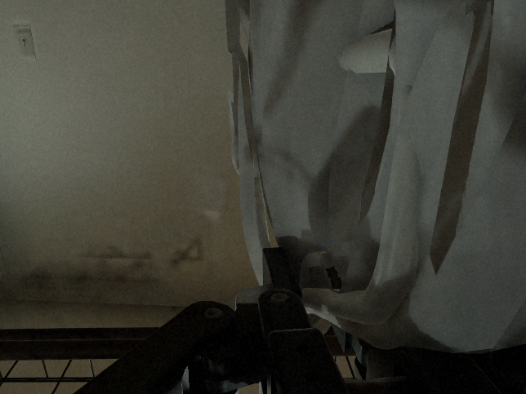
The lateral and vertical move bringing the gripper in line with the clothes rack at pixel (6, 343) is 0.210 meters to the left and 0.148 meters down.
Along the tool axis, the clothes rack at pixel (6, 343) sits beyond the tool tip by 0.177 meters.
